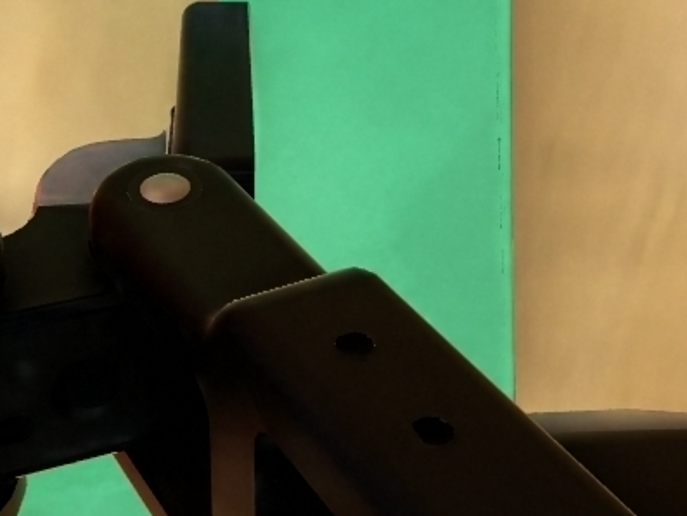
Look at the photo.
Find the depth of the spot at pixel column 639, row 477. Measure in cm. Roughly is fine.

9 cm

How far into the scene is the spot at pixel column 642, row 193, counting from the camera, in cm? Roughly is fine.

25 cm

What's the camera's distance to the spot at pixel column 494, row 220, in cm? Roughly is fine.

21 cm

